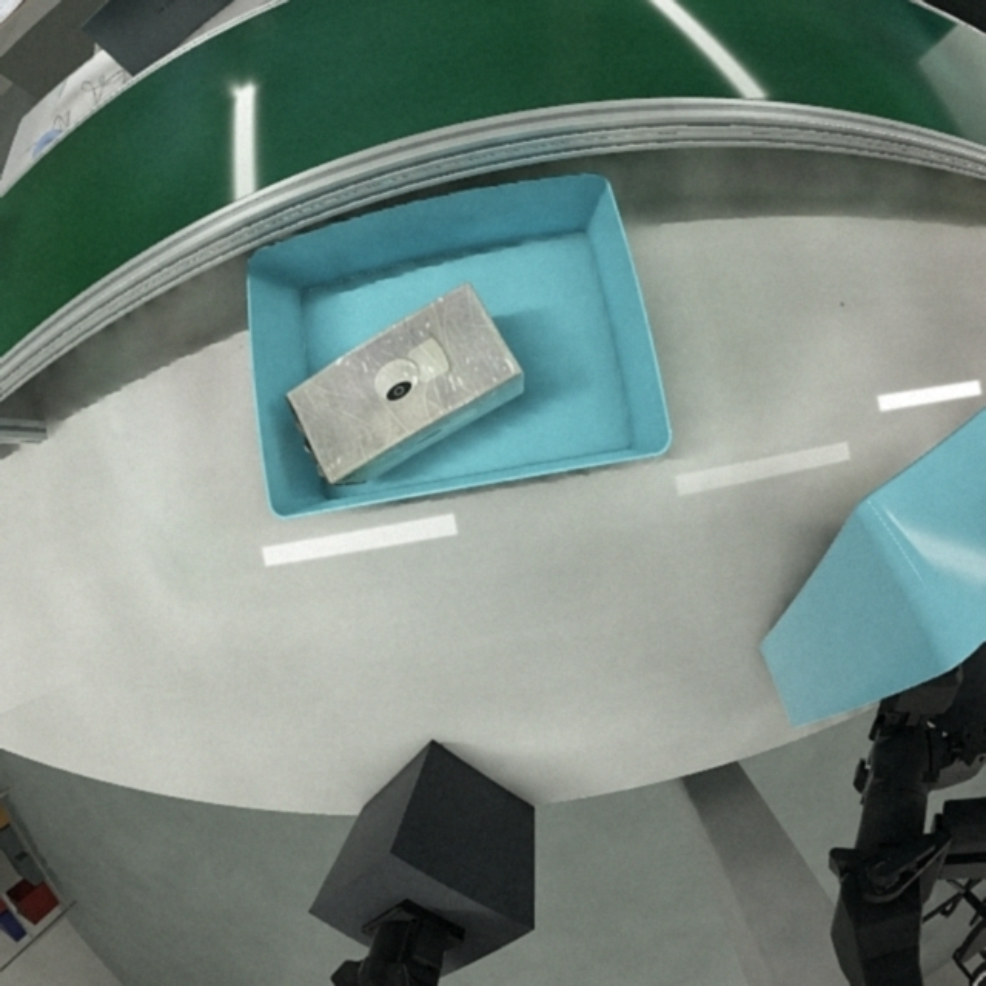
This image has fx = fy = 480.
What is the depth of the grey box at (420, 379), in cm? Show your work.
Actual span ≈ 17.1 cm
Edge pixels: (305, 446), (500, 333)
Apparent span = √((500 − 305)² + (446 − 333)²) = 225 px
Distance = focal length × actual span / apparent span = 480 × 17.1 / 225 = 36.5 cm
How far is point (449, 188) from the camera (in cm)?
42.8
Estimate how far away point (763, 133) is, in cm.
25.3
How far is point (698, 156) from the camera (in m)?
0.41
